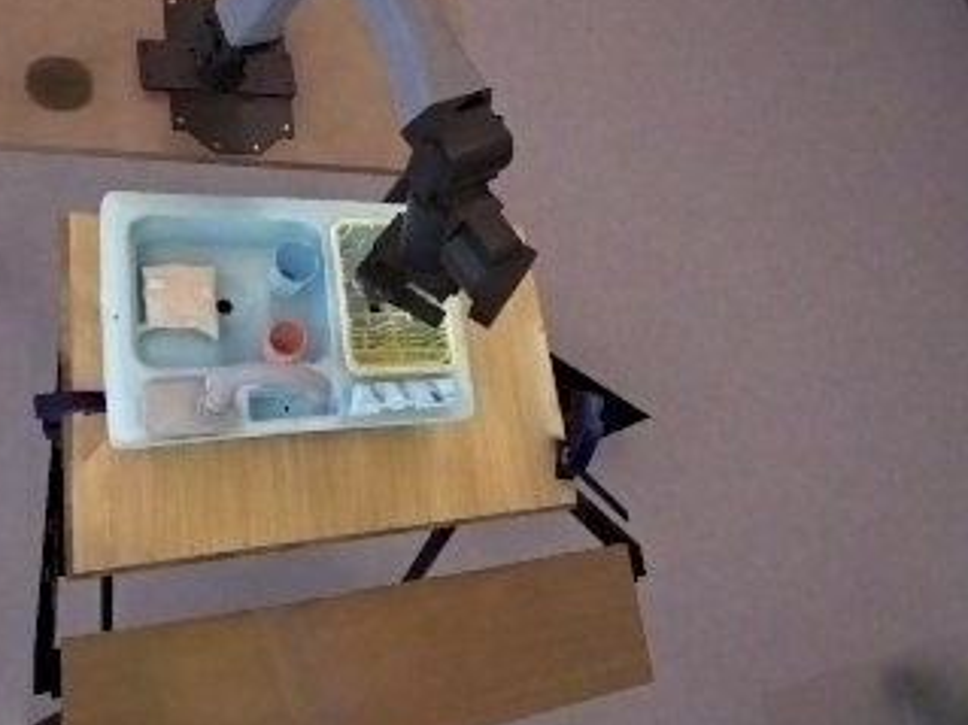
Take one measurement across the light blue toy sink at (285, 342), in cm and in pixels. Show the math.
Physical span ≈ 26.6 cm
Endpoints: (275, 197), (292, 433)
Span in pixels = sqrt((292 - 275)^2 + (433 - 197)^2) = 237 px
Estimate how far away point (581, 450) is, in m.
0.960
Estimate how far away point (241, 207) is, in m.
0.840
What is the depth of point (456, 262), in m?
0.665
